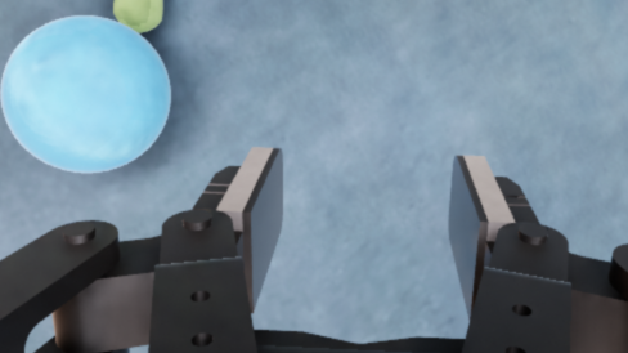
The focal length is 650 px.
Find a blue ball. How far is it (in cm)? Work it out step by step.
Location: (97, 77)
Opposite edges: (27, 36), (144, 152)
Span in the image = sqrt((144 - 27)**2 + (152 - 36)**2) = 165 px
Physical span ~ 6.0 cm
Distance from the camera = focal length * physical span / span in the image = 650 * 6.0 / 165 = 23.6 cm
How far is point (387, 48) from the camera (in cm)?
28.8
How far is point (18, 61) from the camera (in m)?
0.234
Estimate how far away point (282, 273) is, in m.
0.295
